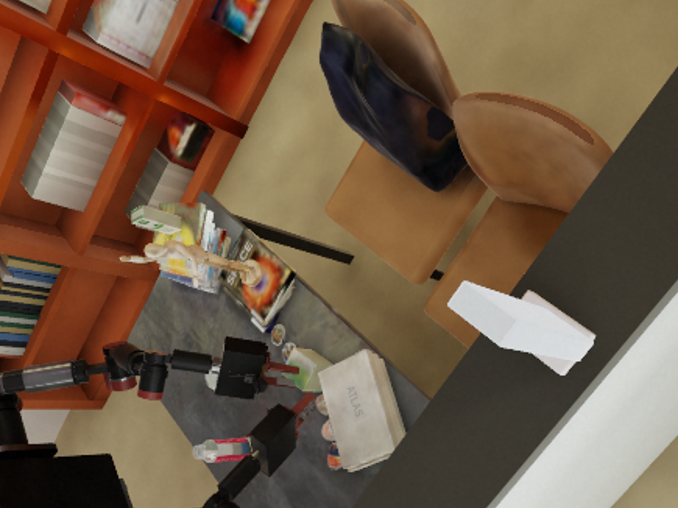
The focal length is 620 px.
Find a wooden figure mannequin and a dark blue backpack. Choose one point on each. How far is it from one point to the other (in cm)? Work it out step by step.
Wooden figure mannequin: pixel (254, 271), depth ~ 161.6 cm
Dark blue backpack: pixel (381, 102), depth ~ 137.8 cm
Difference in the image plane ~ 46.4 cm
Depth difference = 161.6 - 137.8 = 23.8 cm
Straight-line distance = sqrt(difference in the image plane**2 + depth difference**2) = sqrt(46.4**2 + 23.8**2) = 52.1 cm
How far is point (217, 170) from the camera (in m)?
2.953
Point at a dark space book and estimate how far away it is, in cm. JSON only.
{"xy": [273, 285], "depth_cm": 159.5}
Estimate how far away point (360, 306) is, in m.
2.406
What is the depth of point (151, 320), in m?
1.992
